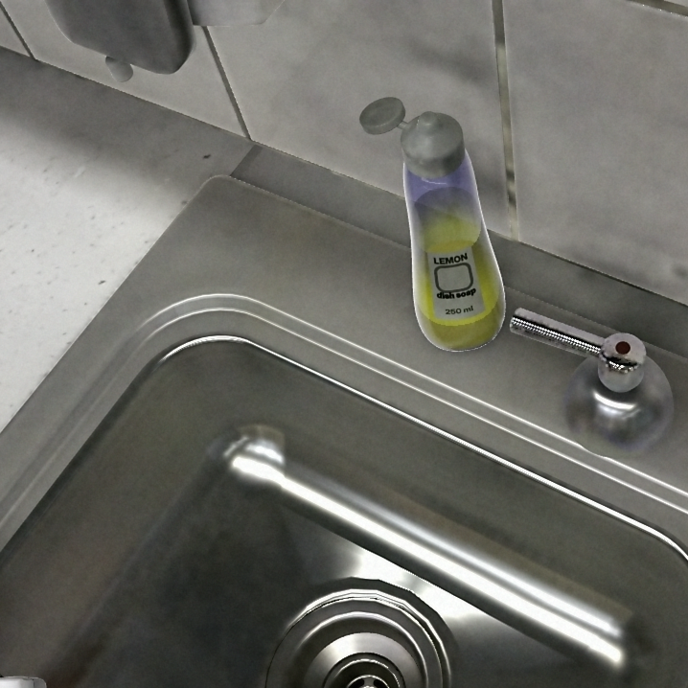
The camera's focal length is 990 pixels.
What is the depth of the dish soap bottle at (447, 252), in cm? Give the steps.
Real size: about 4.3 cm
Opposite edges: (412, 260), (491, 244)
Size in pixels = sqrt((491 - 412)^2 + (260 - 244)^2) = 81 px
Depth = focal length * real size / size in pixels = 990 * 4.3 / 81 = 52.6 cm
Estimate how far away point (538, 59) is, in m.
0.46
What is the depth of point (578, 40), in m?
0.44
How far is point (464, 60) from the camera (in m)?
0.49
